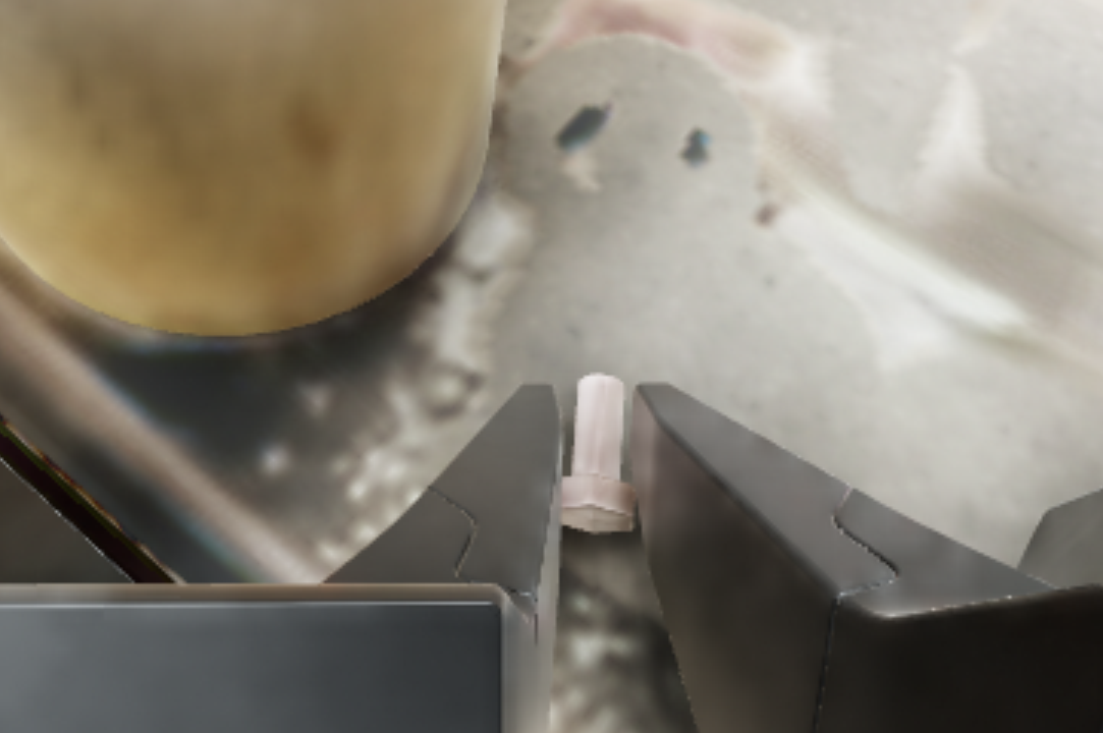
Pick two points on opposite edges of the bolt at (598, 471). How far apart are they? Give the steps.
True span ≈ 1.9 cm
Opposite edges: (598, 376), (598, 530)
Span in pixels = 530 - 376 = 154 px
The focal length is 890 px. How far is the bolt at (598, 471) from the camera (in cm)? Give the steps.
Depth = focal length * true span / span in pixels = 890 * 1.9 / 154 = 11.0 cm
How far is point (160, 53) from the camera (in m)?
0.071
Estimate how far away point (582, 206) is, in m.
0.133
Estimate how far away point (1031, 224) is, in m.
0.134
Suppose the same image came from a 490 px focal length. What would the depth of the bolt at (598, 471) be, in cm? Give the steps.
Depth = focal length * true span / span in pixels = 490 * 1.9 / 154 = 6.0 cm
